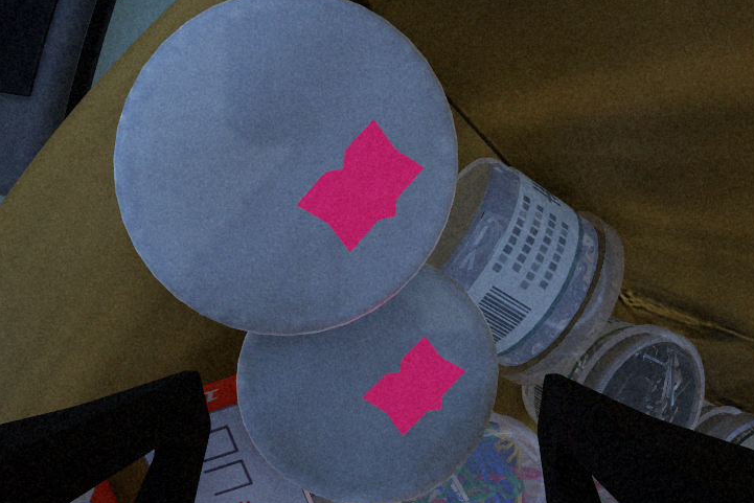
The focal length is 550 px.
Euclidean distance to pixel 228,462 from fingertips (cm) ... 4.8
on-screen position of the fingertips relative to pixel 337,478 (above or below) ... above
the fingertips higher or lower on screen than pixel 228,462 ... higher
